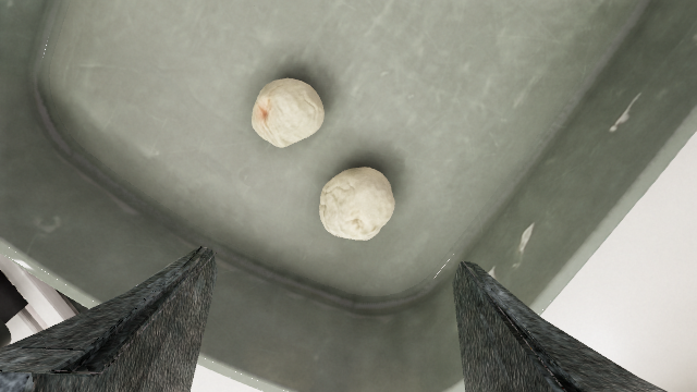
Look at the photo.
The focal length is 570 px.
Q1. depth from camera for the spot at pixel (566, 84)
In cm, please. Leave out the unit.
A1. 25.5

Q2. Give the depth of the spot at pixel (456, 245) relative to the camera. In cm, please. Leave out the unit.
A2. 28.2

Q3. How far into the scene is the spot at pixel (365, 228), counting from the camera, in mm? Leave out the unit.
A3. 250

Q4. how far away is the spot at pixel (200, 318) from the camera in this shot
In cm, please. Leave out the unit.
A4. 13.9

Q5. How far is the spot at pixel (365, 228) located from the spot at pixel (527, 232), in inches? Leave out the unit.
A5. 2.8

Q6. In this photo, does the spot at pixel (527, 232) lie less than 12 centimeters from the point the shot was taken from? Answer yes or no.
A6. No

